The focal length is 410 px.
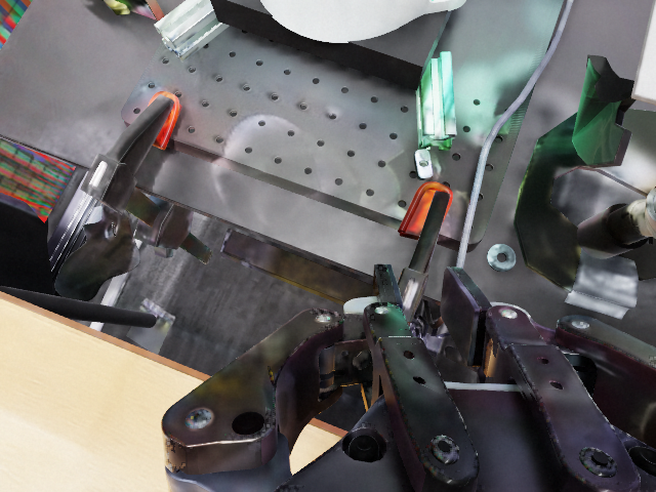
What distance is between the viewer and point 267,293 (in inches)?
45.78

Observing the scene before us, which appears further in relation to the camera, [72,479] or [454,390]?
[72,479]

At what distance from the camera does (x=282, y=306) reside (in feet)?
3.78

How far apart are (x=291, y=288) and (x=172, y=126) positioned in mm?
863

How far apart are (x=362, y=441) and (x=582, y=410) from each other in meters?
0.04

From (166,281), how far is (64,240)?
298 mm

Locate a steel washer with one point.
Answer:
(490,255)

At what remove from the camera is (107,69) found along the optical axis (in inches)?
14.52

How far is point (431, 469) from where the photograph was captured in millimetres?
66

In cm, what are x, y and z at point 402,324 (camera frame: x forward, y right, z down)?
(11.5, 2.1, 2.2)

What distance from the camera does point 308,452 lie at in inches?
10.52

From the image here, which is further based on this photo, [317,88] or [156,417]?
[317,88]

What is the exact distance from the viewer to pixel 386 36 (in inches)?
11.44

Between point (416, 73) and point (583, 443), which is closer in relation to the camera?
point (583, 443)

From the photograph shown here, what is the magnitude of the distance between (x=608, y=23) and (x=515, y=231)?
211mm

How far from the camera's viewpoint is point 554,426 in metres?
0.07

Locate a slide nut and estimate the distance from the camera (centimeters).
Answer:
(423, 174), 31.0 centimeters

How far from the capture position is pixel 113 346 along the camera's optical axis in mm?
290

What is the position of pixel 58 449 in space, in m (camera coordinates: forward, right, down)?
(0.275, -0.179, 0.136)
